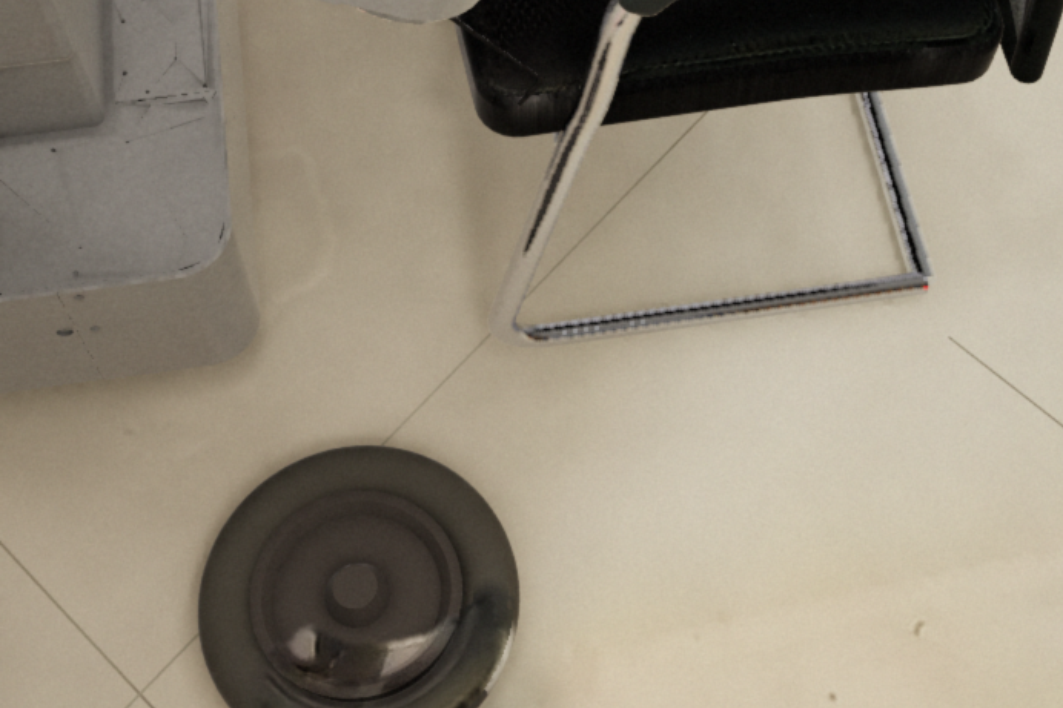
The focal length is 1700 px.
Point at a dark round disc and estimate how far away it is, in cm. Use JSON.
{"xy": [321, 636], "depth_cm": 153.1}
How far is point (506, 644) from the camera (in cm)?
151.7
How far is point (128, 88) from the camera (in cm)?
157.1
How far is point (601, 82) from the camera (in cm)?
130.0
